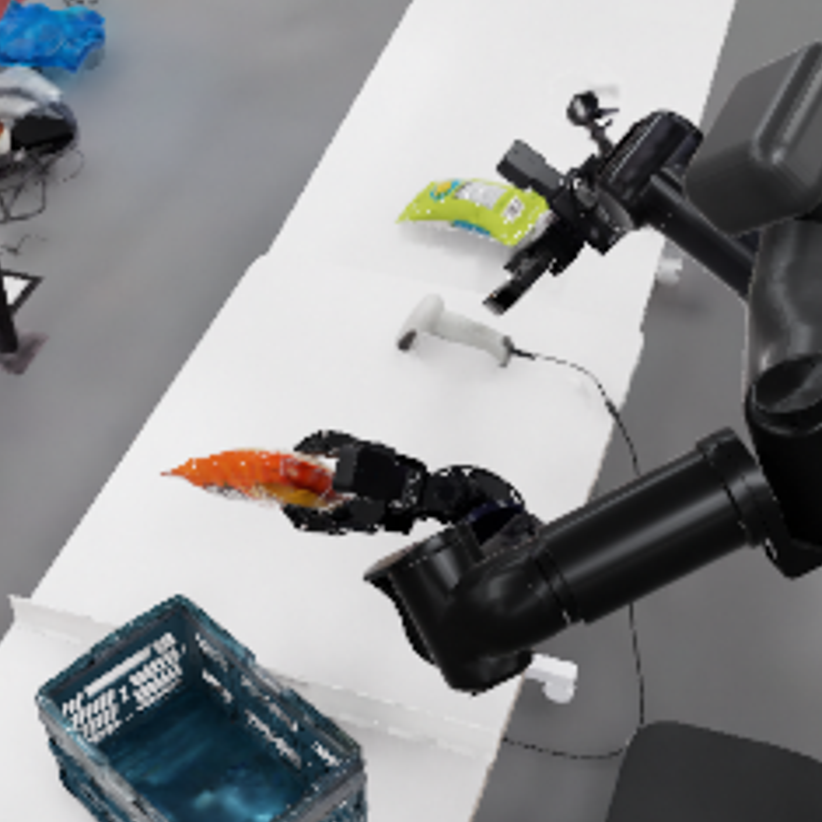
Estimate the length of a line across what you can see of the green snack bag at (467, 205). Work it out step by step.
True size: about 20.0 cm
Endpoints: (416, 195), (538, 219)
Size in pixels = sqrt((538 - 416)^2 + (219 - 195)^2) = 124 px
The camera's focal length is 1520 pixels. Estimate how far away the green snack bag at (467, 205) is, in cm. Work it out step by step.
Depth = focal length * true size / size in pixels = 1520 * 20.0 / 124 = 245.2 cm
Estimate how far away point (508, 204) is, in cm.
233.8
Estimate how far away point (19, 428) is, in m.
3.216
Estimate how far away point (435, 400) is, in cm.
209.2
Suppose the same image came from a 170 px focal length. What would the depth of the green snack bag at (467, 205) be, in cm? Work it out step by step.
Depth = focal length * true size / size in pixels = 170 * 20.0 / 124 = 27.4 cm
